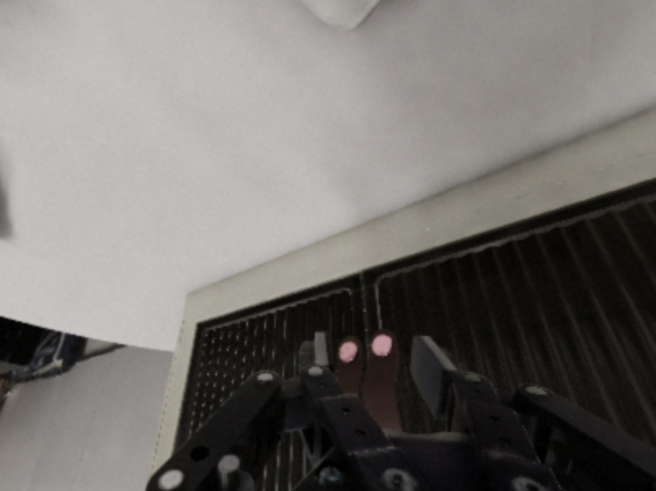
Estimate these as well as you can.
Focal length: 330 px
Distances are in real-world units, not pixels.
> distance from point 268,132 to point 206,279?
20.2 cm
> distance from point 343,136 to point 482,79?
7.7 cm
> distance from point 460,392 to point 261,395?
6.6 cm
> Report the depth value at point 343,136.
22.3 cm
